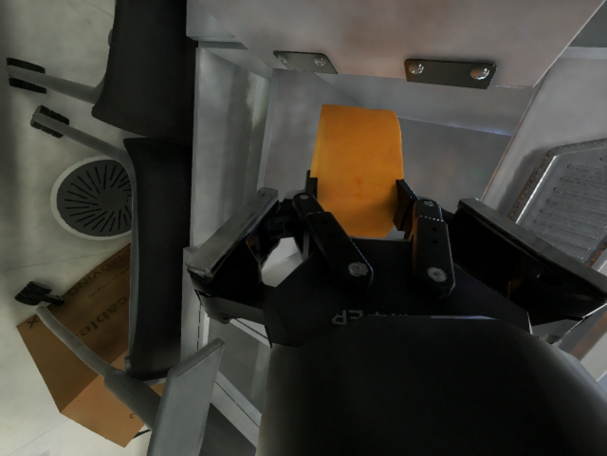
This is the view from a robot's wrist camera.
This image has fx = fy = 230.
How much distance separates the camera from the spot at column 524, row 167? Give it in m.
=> 0.133 m
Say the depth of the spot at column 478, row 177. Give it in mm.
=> 373 mm
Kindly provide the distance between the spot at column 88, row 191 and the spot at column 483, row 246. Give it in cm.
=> 82.5 cm
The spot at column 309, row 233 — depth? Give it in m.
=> 0.099 m
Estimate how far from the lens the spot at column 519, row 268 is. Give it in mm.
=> 88 mm
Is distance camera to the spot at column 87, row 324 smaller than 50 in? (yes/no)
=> yes
